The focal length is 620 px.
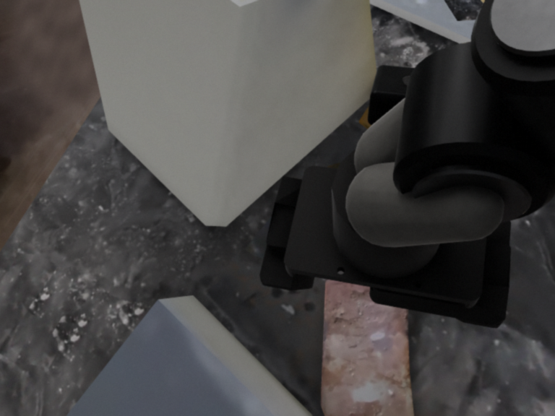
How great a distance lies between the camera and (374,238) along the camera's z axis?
276mm

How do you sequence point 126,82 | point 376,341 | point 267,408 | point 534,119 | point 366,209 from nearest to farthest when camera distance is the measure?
point 534,119 → point 366,209 → point 267,408 → point 376,341 → point 126,82

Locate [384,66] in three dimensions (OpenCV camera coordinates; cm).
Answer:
(6.5, -8.6, 38.2)

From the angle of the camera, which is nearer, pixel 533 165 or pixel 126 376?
pixel 533 165

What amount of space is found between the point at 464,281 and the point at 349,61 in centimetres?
23.7

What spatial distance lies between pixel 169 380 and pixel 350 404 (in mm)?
134

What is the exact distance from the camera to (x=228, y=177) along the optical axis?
18.97 inches

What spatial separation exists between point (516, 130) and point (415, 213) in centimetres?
4.8

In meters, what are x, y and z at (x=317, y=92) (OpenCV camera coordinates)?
(0.031, -0.091, 0.489)

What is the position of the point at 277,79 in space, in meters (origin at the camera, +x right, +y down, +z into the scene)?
(0.000, -0.089, 0.428)

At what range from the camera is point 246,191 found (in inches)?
20.33

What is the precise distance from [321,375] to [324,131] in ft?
0.689

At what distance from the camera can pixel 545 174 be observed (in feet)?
0.712

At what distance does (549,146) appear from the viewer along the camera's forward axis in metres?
0.199

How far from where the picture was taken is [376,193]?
26.3 centimetres

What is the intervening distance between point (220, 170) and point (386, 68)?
156 millimetres

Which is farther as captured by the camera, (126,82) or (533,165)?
(126,82)

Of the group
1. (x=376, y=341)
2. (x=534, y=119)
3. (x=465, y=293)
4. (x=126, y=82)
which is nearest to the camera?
(x=534, y=119)

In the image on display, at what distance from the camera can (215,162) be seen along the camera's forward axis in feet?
1.534

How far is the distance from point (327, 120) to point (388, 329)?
0.604 ft

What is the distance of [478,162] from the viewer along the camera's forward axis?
8.54 inches

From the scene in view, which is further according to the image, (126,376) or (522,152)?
(126,376)

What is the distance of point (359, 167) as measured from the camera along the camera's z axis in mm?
290
